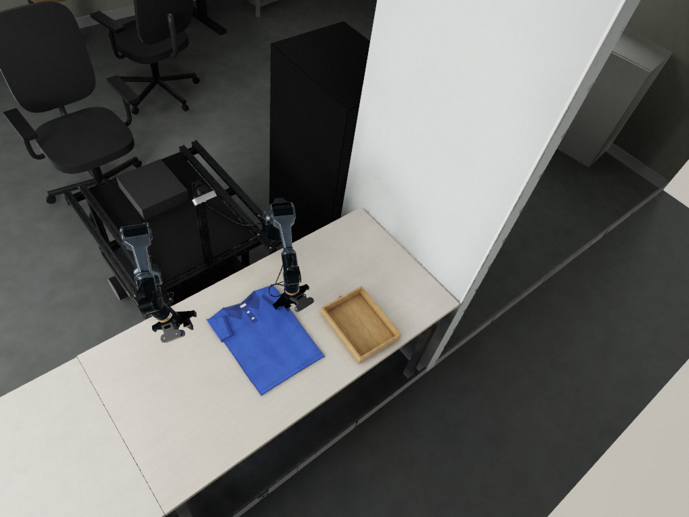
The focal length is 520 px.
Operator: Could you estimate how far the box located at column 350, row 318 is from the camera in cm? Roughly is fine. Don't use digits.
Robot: two hundred twenty-two centimetres
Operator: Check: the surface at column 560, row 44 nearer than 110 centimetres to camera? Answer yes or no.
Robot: no
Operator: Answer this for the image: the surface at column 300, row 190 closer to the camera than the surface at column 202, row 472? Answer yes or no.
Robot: no
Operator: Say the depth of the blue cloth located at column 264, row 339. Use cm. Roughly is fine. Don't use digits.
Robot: two hundred eleven centimetres
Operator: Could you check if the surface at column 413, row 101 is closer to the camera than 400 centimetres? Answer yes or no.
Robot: yes
